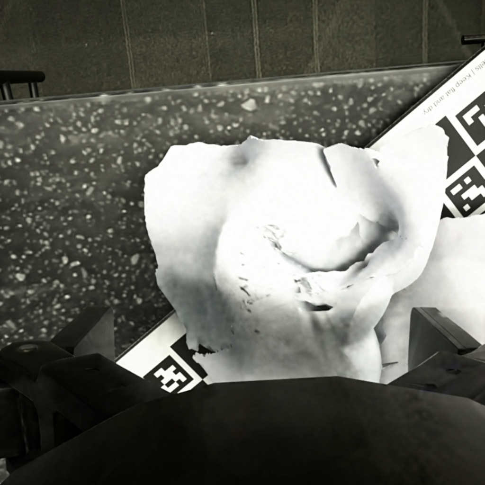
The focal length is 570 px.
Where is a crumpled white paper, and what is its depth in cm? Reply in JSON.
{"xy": [281, 225], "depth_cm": 17.6}
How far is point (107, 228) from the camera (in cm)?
23.2
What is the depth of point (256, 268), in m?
0.169
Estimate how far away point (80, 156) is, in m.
0.223
